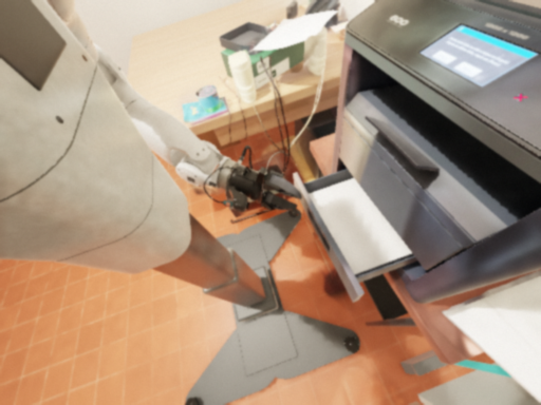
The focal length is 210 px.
As for the flat turquoise rectangular slab at column 191, row 110 and the white paper sheet at column 281, row 40, the farther away is the flat turquoise rectangular slab.
In camera coordinates, the surface at column 492, row 353 has a depth of 0.34 m.
The distance between the lens and the surface at column 5, row 88 is 0.12 m.
